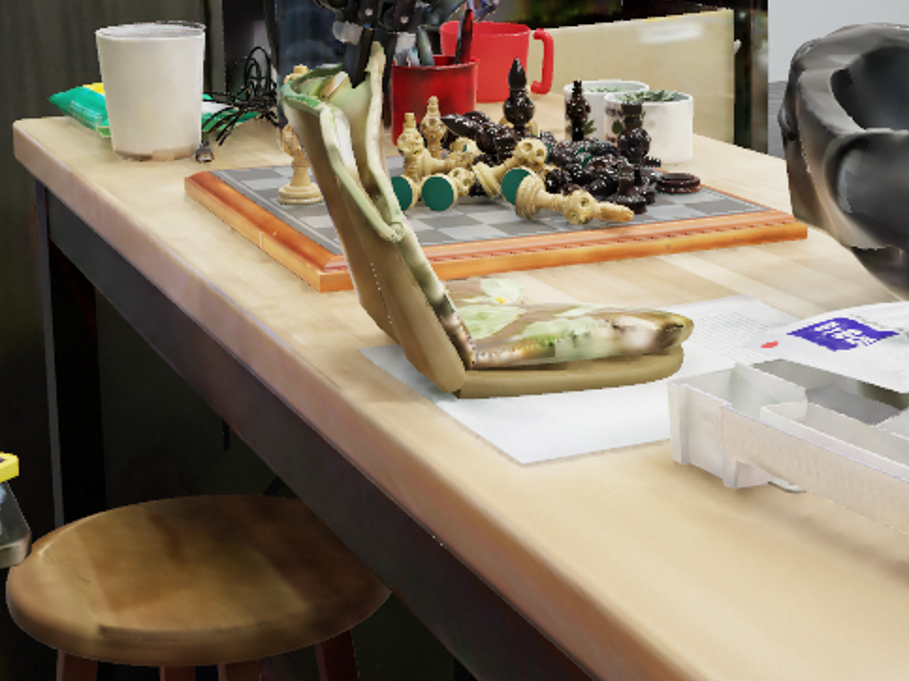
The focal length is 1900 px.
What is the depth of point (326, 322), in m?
1.217
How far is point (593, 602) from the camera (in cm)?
79.5
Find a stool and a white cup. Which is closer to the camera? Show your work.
Stool: pixel (177, 619), depth ≈ 148.5 cm
White cup: pixel (136, 89), depth ≈ 177.6 cm
Compare the depths: 148.5 < 177.6
Answer: stool
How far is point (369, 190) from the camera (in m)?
1.032
